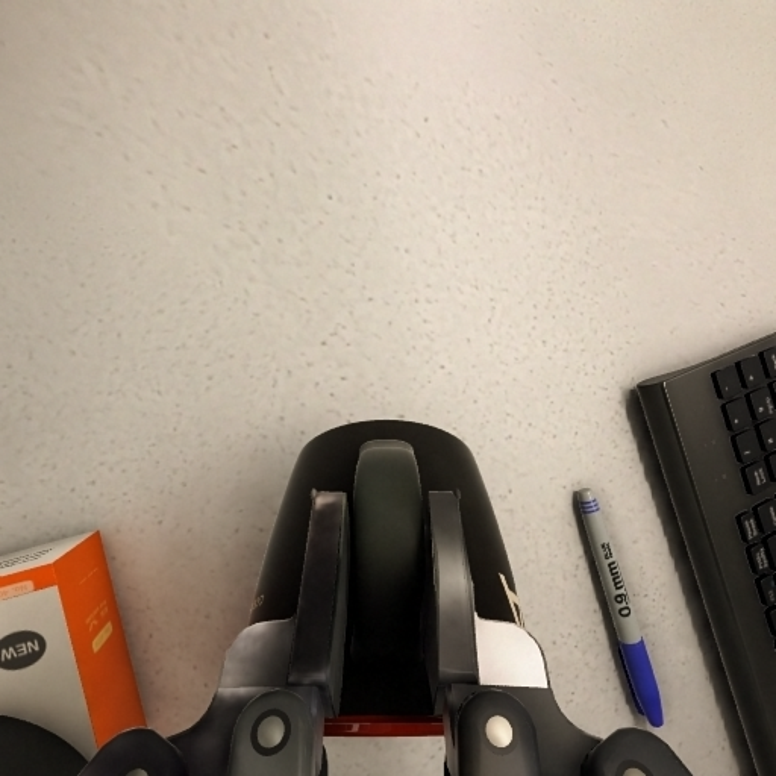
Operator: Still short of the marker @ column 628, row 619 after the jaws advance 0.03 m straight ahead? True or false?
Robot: True
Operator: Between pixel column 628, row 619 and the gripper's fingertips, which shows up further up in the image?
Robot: The gripper's fingertips
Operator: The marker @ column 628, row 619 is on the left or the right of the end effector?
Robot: right
